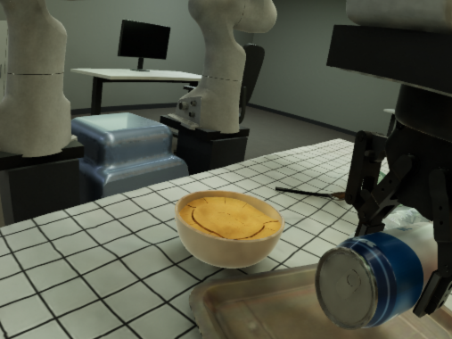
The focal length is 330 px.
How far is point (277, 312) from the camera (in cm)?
28.5
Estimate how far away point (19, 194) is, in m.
0.481
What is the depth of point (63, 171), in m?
0.541
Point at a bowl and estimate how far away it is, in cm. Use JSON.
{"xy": [190, 239], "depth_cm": 30.7}
